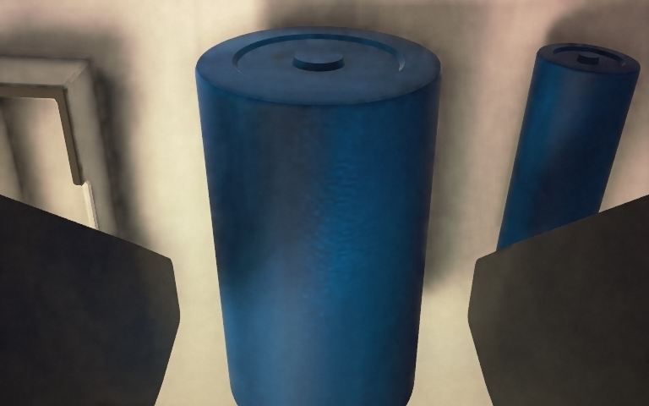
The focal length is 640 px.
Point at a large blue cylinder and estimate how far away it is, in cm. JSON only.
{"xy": [273, 104], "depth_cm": 7.2}
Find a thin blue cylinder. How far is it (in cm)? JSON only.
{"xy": [572, 90], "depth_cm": 8.9}
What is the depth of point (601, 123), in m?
0.09
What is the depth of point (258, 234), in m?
0.08
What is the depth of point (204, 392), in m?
0.14
